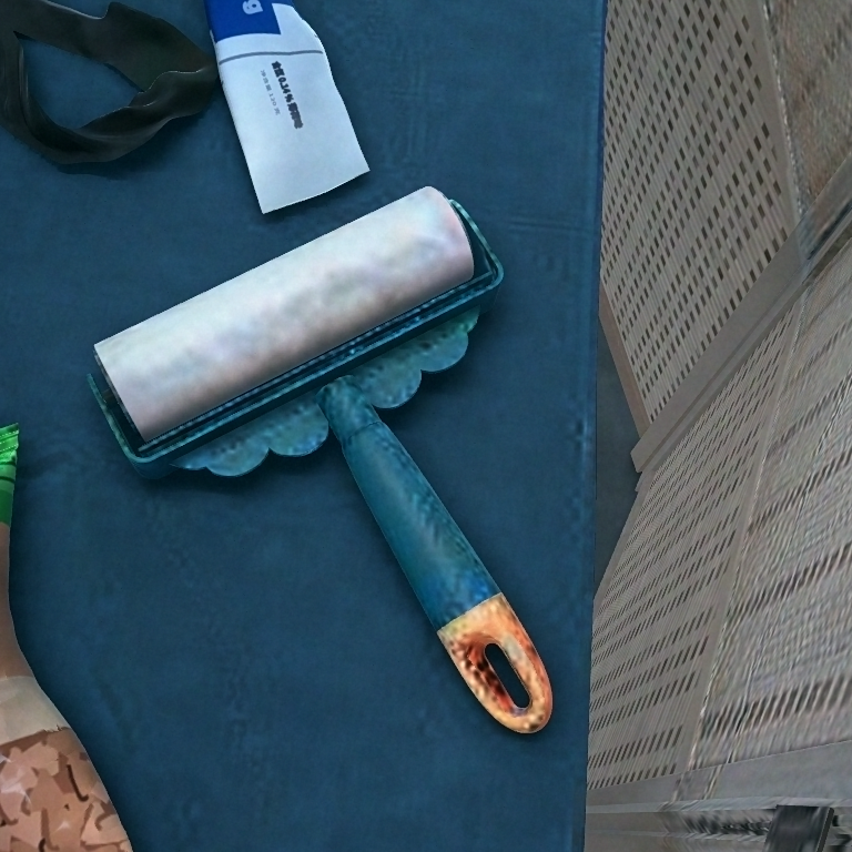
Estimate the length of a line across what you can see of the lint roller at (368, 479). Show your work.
True size ≈ 18.6 cm
Edges: (265, 262), (465, 681)
Apparent size = √((465 − 265)² + (681 − 262)²) = 464 px
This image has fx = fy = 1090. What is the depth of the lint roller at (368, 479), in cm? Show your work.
Distance from the camera = focal length × true size / apparent size = 1090 × 18.6 / 464 = 43.7 cm
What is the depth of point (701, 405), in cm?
101.3
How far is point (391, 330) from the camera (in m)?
0.454
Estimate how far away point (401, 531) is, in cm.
42.6
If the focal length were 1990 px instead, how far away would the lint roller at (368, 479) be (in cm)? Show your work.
Distance from the camera = focal length × true size / apparent size = 1990 × 18.6 / 464 = 79.8 cm
